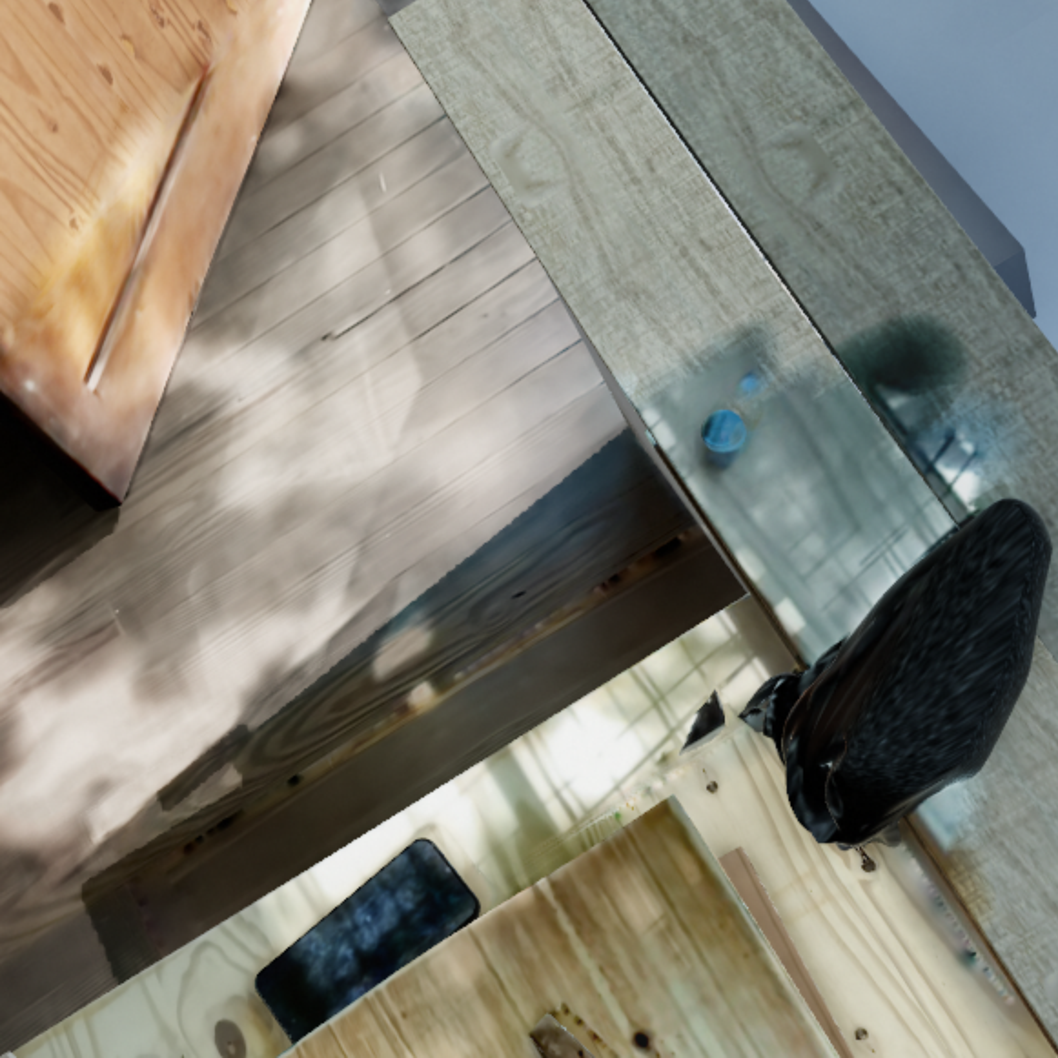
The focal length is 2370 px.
Determine whether the blue bottle cap at (725,423) is narrower than 0.02 m. Answer yes or no.
no
Quick check: how far is the blue bottle cap at (725,423) from the black triangular scrap at (711,711), in metres? Number only.
0.21
